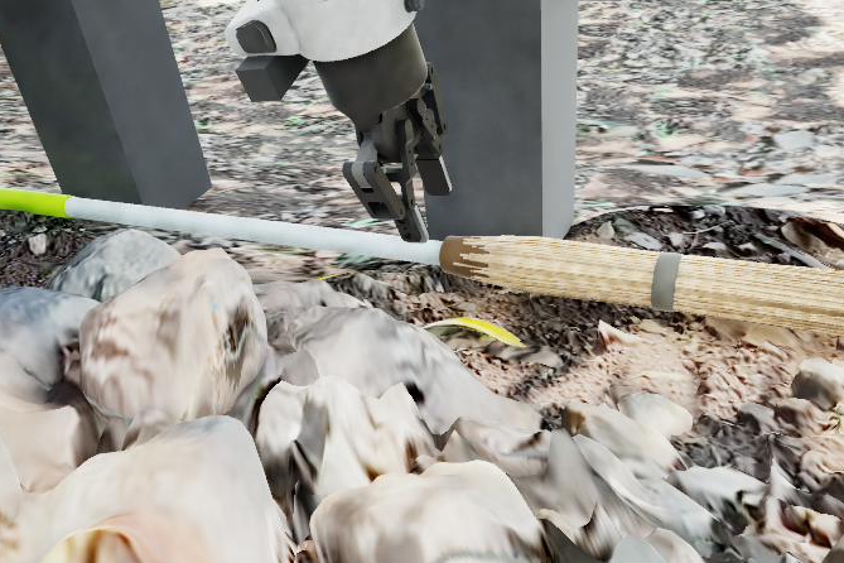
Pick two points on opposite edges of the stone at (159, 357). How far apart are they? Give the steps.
Actual span ≈ 11.8 cm
Edge pixels: (86, 397), (259, 304)
Span in the image = √((259 − 86)² + (397 − 304)²) = 196 px
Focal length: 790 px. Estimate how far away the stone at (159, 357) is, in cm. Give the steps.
Depth = focal length × actual span / span in the image = 790 × 11.8 / 196 = 47.6 cm
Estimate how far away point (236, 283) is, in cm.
51.0
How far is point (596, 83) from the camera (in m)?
2.005
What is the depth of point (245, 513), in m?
0.383
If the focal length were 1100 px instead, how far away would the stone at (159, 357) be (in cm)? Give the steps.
Depth = focal length × actual span / span in the image = 1100 × 11.8 / 196 = 66.2 cm
